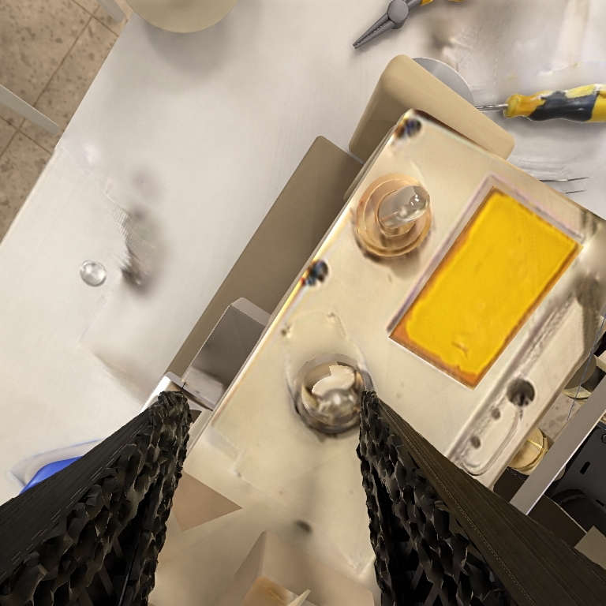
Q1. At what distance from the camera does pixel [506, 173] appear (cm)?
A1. 11.3

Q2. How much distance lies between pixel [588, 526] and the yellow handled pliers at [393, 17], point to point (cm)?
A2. 49.7

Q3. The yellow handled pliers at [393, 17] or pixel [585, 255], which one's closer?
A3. pixel [585, 255]

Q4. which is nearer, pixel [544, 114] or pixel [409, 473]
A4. pixel [409, 473]

